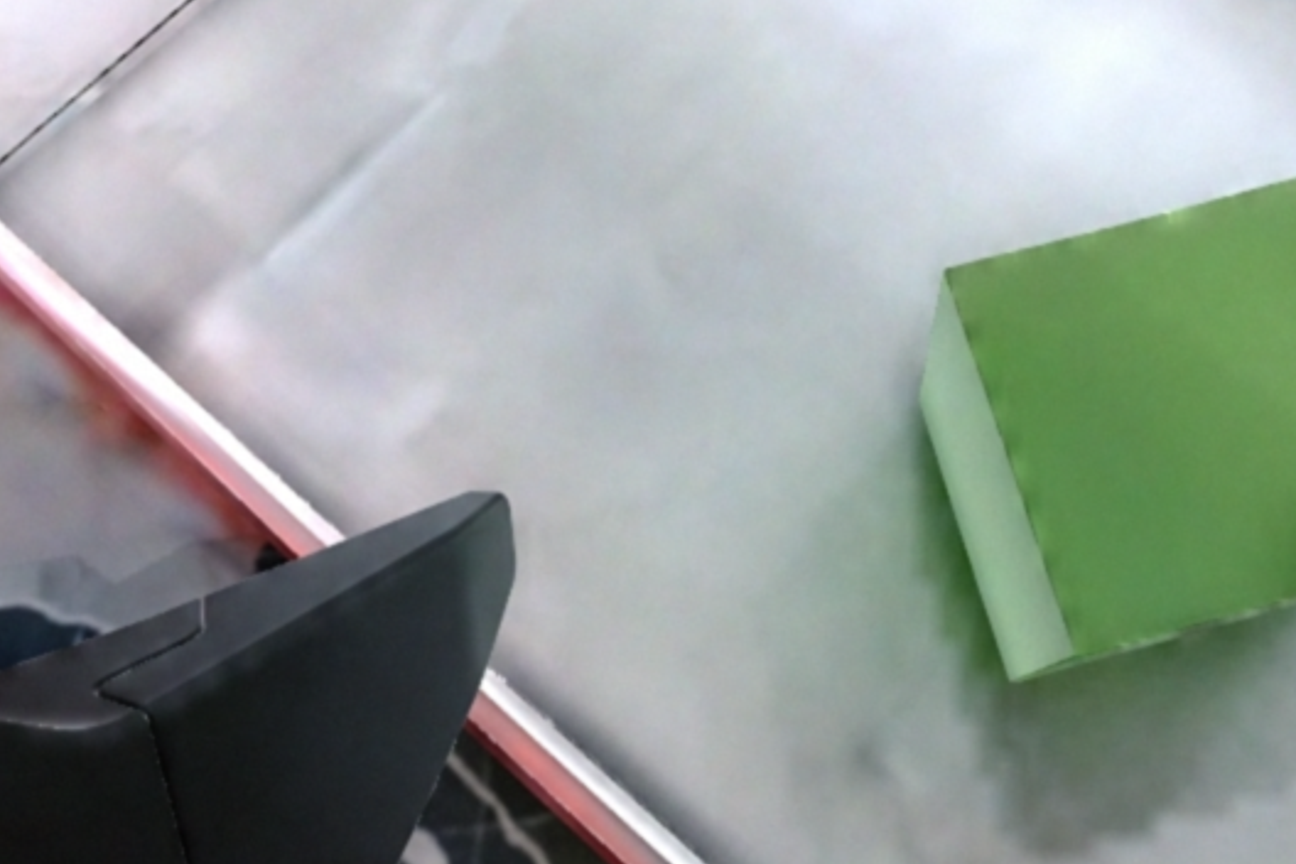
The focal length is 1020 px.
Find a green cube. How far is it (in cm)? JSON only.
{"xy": [1135, 379], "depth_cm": 14.7}
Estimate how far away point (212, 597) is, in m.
0.077
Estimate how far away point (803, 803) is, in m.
0.186
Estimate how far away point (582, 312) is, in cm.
22.1
